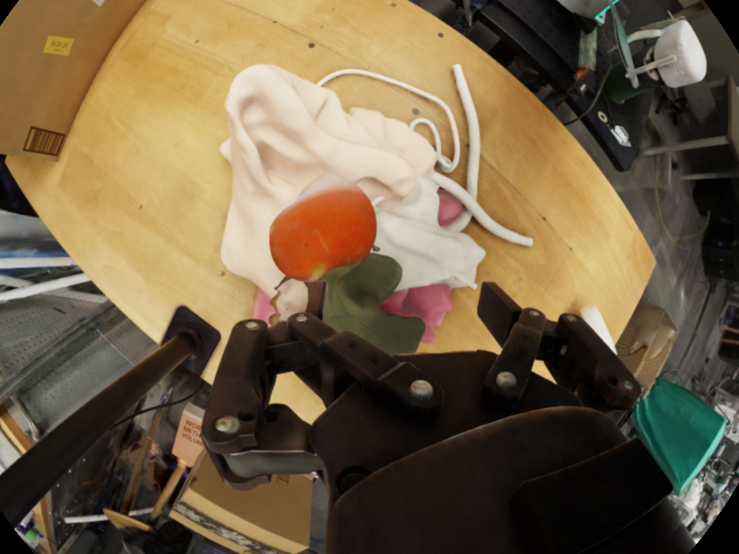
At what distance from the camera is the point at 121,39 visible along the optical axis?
0.807 feet

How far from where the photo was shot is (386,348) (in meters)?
0.242

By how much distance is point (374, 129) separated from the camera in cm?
27.3

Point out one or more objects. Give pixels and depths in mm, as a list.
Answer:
- thick white rope (471, 197): 313 mm
- thin white cord (445, 167): 323 mm

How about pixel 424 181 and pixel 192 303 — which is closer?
pixel 424 181

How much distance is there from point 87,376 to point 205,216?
866mm

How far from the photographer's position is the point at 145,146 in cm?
29.1

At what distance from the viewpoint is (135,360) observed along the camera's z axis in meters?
0.854

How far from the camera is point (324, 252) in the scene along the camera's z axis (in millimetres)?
198

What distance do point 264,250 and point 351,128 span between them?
135 millimetres

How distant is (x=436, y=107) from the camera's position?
0.318m

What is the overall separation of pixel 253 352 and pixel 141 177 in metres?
0.367

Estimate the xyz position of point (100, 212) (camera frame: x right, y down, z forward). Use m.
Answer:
(-0.382, -0.089, 0.297)

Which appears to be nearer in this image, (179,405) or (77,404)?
(77,404)

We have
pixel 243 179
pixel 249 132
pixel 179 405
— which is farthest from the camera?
pixel 179 405

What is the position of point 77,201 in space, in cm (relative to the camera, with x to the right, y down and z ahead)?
(-44.1, -11.1, 28.8)

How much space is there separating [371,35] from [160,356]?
454mm

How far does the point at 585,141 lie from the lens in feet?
4.024
